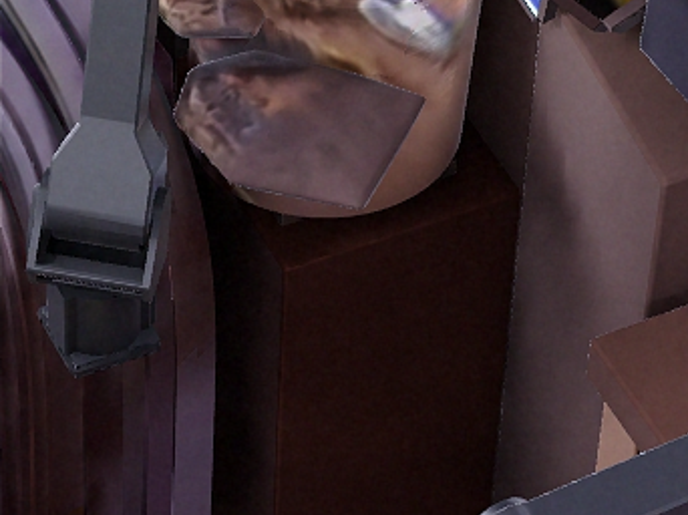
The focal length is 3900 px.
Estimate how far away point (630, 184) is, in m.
2.813
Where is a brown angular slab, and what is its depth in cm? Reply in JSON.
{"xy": [258, 143], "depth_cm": 281.6}
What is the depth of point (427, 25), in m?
2.885
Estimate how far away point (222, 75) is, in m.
2.864
